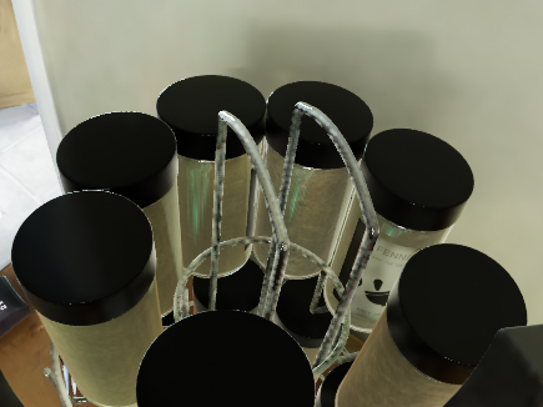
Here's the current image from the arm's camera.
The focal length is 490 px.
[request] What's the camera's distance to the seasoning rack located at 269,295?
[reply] 0.138 meters
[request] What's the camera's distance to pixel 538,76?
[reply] 0.212 meters
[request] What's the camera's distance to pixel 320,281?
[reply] 0.223 meters
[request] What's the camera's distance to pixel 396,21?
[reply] 0.242 meters
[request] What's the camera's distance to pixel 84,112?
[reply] 0.487 meters
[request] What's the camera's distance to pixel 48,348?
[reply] 0.353 meters
